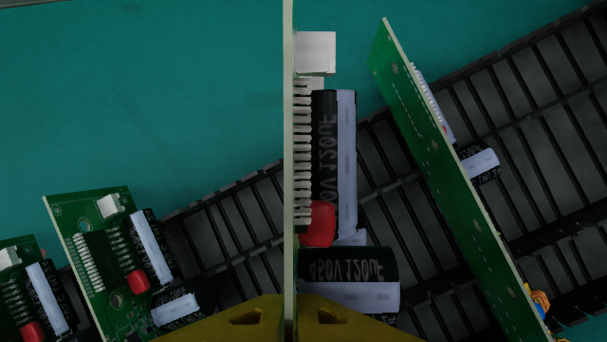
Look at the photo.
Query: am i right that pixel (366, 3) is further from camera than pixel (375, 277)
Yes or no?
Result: Yes
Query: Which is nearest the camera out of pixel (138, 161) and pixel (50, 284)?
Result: Pixel (50, 284)
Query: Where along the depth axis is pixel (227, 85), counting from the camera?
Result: 0.262 m
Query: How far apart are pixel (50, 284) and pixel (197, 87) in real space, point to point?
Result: 0.138 m
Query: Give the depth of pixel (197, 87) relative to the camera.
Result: 0.264 m
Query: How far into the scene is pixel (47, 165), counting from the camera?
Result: 0.273 m
